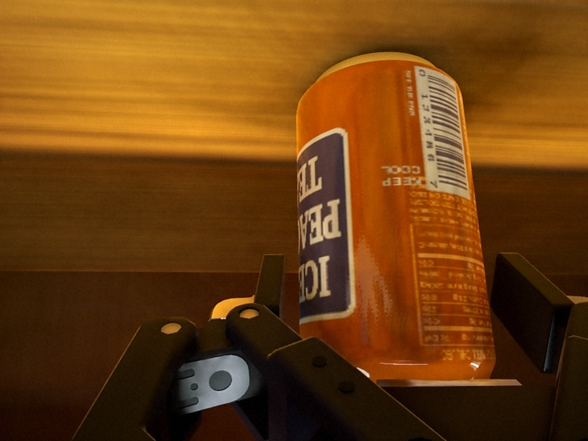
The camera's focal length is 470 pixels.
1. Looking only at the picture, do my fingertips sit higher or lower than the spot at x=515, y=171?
In the picture, the fingertips appear lower than the spot at x=515, y=171.
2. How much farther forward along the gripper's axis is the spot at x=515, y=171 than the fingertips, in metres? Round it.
0.09 m.
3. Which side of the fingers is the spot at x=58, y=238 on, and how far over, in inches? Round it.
I'd say 8 in to the left.
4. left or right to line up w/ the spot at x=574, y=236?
That's right.
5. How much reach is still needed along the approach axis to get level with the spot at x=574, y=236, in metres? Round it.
Something like 0.20 m.
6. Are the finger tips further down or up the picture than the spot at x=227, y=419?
The finger tips are further up in the picture.
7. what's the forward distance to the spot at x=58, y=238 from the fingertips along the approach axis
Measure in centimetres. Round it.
It's 18 cm.
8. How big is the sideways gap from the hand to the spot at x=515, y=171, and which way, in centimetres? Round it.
For the spot at x=515, y=171: 8 cm to the right.
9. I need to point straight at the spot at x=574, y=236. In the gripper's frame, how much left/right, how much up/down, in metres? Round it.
To line the gripper up with the spot at x=574, y=236 in its own frame, it should move 0.19 m to the right and 0.06 m down.
